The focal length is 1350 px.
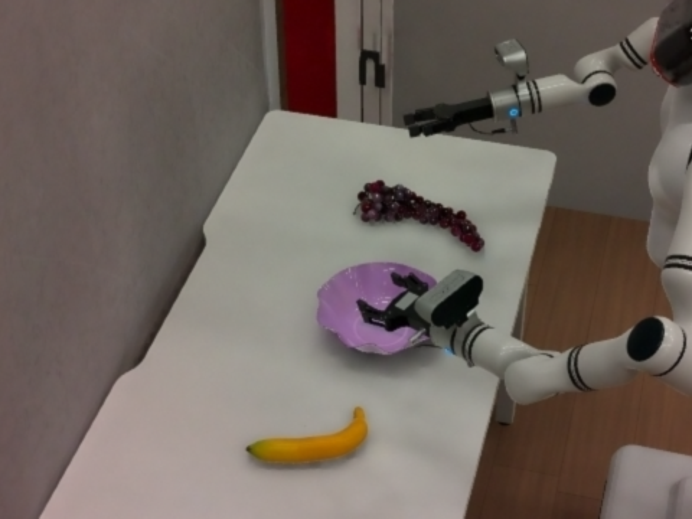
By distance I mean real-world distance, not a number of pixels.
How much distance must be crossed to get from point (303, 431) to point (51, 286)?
460 millimetres

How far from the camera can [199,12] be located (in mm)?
2325

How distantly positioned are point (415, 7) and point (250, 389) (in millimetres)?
1556

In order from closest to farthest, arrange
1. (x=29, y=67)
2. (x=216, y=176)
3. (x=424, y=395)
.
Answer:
(x=29, y=67) → (x=424, y=395) → (x=216, y=176)

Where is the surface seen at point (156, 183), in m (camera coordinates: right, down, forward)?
(-0.315, -0.126, 2.261)

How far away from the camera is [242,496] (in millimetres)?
2019

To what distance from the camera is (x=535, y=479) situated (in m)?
2.99

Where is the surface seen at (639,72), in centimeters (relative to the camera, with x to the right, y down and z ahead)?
(73.9, -47.0, 338.8)

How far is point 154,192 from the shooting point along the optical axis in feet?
7.42

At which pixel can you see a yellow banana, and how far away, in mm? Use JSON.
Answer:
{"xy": [315, 453], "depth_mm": 2041}

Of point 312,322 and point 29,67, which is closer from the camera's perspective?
point 29,67

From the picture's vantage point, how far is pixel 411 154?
2667mm

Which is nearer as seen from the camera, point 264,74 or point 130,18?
point 130,18

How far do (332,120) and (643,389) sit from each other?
1.04 meters

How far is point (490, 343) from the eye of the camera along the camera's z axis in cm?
179.8

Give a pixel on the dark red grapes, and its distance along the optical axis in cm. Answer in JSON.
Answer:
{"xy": [381, 203], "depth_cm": 250.5}

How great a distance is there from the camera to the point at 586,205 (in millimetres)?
3695

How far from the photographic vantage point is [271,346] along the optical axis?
7.416ft

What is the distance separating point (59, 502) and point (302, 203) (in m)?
0.79
